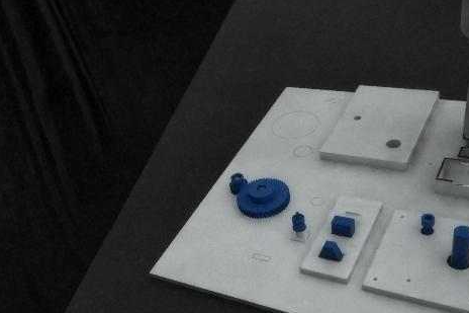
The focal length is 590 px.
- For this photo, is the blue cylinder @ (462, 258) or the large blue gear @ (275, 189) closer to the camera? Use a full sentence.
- Between the blue cylinder @ (462, 258) and the large blue gear @ (275, 189), the one that comes first in depth is the blue cylinder.
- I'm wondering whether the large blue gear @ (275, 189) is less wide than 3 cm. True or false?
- false
